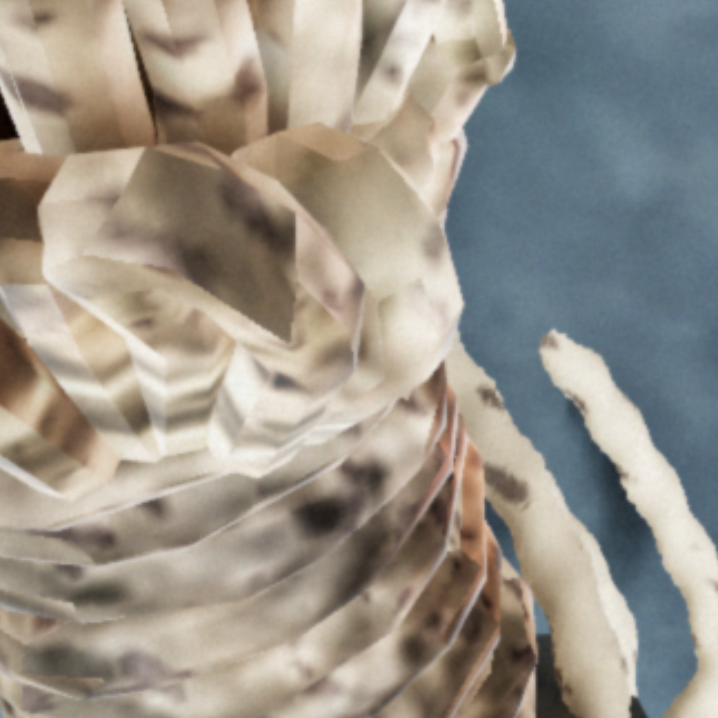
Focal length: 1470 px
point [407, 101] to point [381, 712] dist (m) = 0.045
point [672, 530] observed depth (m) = 0.171
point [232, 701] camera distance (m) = 0.096
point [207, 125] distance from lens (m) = 0.067
